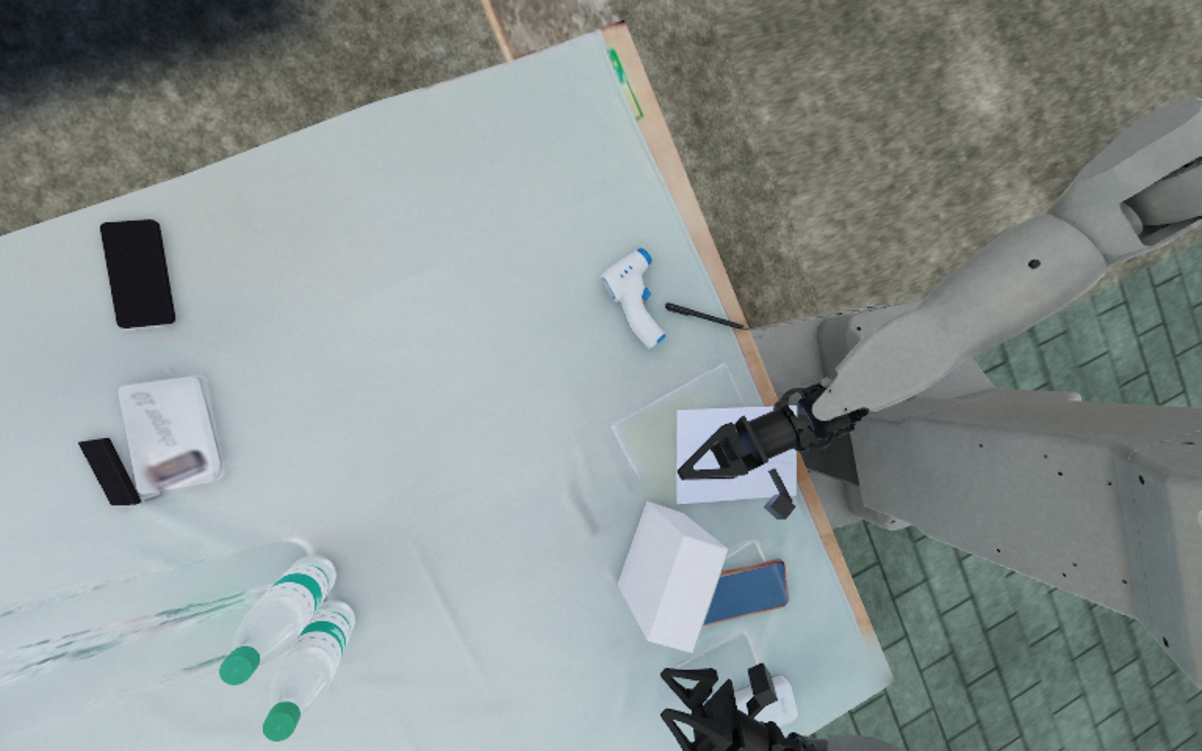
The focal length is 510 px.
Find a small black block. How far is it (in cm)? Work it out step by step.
Pixel: (111, 476)
Edges: (93, 439), (127, 505)
Span in pixels = sqrt((127 - 93)^2 + (505 - 439)^2) = 74 px
Real span ≈ 9.5 cm
Depth = focal length * real span / span in pixels = 510 * 9.5 / 74 = 65.5 cm
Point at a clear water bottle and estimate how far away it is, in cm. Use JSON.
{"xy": [327, 640], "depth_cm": 62.6}
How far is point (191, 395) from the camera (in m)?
0.668
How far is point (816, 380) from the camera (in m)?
1.185
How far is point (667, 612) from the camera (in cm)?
64.9
